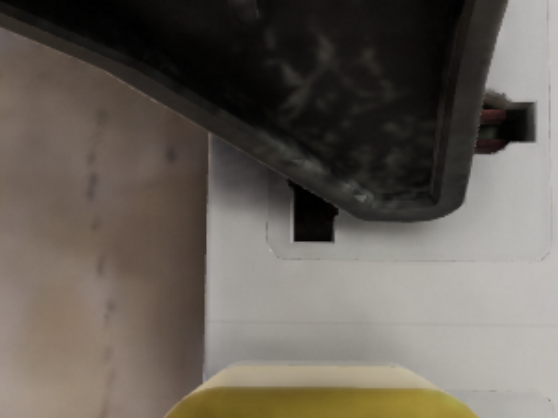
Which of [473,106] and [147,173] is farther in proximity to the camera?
[147,173]

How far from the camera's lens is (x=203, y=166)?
15.5 centimetres

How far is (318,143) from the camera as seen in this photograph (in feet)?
0.359

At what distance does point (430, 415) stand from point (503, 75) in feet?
0.199

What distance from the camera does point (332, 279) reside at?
12.1 cm

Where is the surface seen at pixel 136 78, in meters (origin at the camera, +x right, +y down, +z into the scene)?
(-0.014, -0.012, 0.097)

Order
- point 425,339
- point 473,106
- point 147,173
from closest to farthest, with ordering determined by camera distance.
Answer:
point 473,106, point 425,339, point 147,173

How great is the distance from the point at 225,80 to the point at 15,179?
2.54 inches

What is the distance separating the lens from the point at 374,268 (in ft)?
0.398

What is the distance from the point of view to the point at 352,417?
0.244 ft

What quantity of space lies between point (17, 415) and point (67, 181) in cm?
3.6

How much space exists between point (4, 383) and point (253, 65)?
76 millimetres

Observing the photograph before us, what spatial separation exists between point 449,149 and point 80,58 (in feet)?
0.127

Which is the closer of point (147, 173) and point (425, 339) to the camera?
point (425, 339)

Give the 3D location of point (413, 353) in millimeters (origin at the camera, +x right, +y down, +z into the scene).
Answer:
(16, 17, 120)

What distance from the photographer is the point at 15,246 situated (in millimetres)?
155

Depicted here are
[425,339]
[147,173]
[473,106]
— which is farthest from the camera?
[147,173]

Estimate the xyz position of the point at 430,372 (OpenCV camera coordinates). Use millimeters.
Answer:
(18, 19, 120)

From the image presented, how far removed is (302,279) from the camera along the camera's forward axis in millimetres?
121

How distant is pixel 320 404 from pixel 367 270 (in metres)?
0.047

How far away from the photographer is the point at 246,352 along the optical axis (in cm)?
12.1

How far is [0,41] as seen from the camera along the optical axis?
15.8 centimetres
